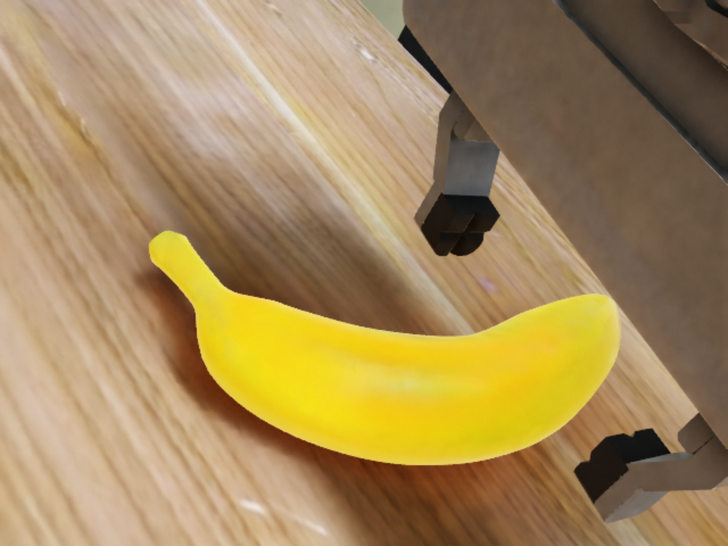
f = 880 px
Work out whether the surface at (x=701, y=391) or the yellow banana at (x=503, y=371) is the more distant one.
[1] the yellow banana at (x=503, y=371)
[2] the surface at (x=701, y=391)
1

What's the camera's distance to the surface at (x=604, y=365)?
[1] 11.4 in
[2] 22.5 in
1

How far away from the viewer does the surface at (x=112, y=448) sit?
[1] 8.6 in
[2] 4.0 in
1

